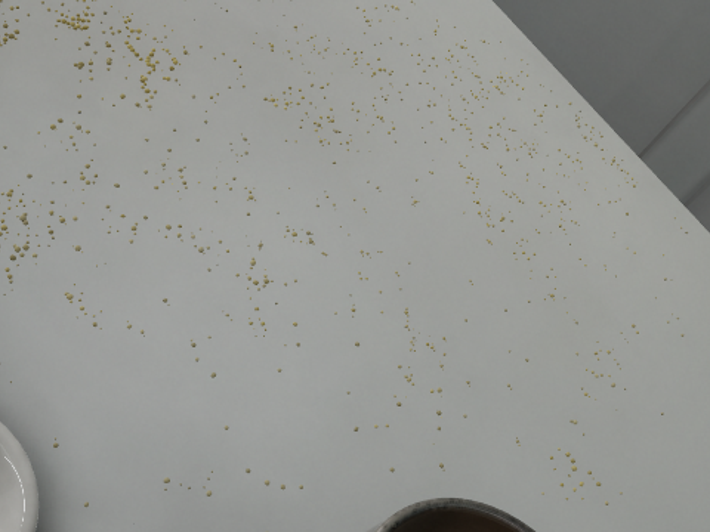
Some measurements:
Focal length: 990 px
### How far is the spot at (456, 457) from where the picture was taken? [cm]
roughly 34.3cm

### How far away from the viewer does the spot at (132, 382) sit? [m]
roughly 0.301m

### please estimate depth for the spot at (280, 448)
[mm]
roughly 311mm

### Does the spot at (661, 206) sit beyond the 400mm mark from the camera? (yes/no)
yes

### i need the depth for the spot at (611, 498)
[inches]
roughly 14.4in

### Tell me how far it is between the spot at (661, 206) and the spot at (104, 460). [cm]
roughly 34.9cm

